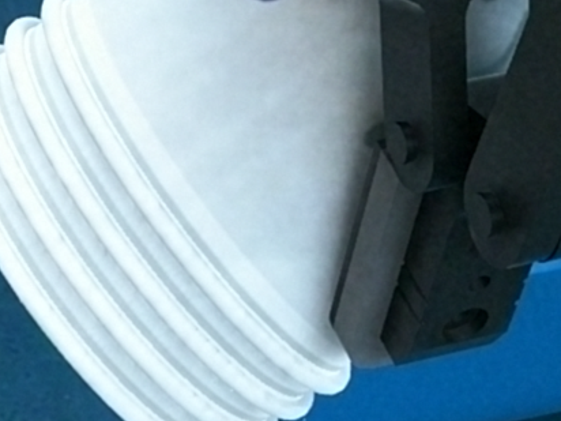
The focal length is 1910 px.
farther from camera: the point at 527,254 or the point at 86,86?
the point at 86,86
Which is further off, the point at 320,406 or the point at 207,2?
the point at 320,406
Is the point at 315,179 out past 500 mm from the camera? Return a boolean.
false
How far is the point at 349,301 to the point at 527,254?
about 49 mm
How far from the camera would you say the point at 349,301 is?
about 247 mm
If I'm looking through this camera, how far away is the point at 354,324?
about 247 mm
